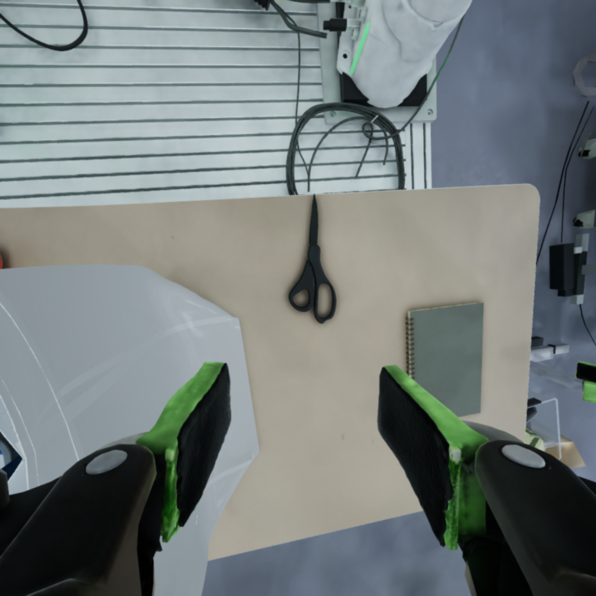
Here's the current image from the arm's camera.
Tell me the distance from the viewpoint to the scissors near (314, 264). (Unit: inches) Leave out the unit. Answer: 13.4
Estimate depth: the spiral notebook near (436, 367). (Unit: inches) Leave out the unit. Answer: 15.5
Find which of the point at (199, 112) and the point at (465, 162) lies farther from the camera. Answer: point at (465, 162)
Guess how far the point at (493, 216) is from the lens. (Unit: inches) Leave out the unit. Answer: 15.0
